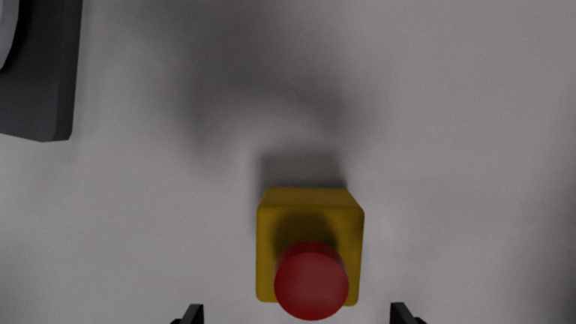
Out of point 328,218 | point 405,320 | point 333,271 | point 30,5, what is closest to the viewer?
point 405,320

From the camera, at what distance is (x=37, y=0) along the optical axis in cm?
18.4

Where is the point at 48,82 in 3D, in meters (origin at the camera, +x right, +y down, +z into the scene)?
(-0.180, -0.060, 0.193)

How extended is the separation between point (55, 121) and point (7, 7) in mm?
75

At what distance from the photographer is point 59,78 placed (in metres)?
0.19

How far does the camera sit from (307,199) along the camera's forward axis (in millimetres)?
174

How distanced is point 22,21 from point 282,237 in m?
0.24

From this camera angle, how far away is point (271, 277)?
0.17 metres

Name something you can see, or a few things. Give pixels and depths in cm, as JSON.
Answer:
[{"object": "emergency stop button", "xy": [297, 235], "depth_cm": 16.2}]

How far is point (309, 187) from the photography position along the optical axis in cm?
20.6

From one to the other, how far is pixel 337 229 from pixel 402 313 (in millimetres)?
58

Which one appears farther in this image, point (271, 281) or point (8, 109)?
point (8, 109)

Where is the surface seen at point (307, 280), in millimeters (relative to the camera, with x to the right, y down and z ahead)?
(10, 62, 134)

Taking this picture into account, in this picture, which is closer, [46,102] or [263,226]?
[263,226]

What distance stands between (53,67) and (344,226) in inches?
9.44

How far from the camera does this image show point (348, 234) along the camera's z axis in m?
0.16

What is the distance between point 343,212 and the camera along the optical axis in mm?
160

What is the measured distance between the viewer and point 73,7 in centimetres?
19.2
